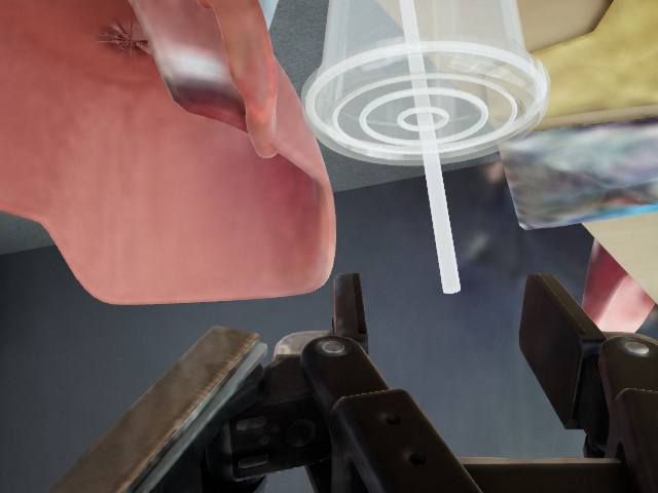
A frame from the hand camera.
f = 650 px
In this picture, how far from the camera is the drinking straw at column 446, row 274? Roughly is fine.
I'd say 22 centimetres.
